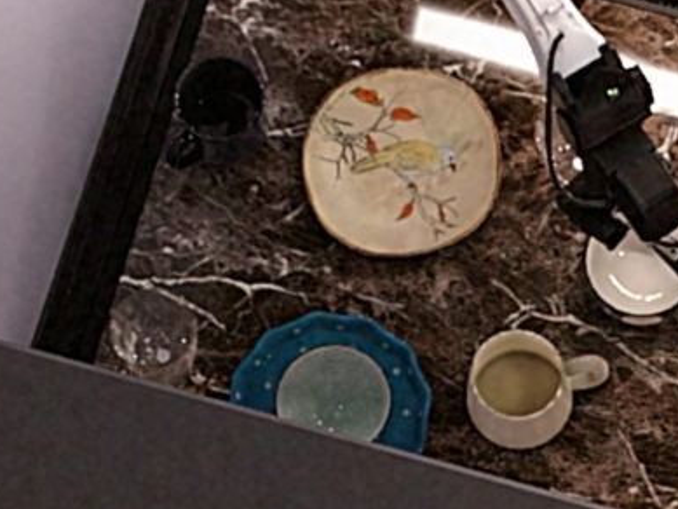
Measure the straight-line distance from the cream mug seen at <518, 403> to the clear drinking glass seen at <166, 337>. 0.35 m.
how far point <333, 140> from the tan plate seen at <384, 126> 0.05 m.
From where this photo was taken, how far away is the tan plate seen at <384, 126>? 4.51 m.
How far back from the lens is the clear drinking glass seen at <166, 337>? 4.46 m.
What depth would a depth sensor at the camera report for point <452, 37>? 4.55 m.
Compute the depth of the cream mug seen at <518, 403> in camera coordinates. 4.41 m.
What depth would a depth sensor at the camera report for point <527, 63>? 4.53 m.
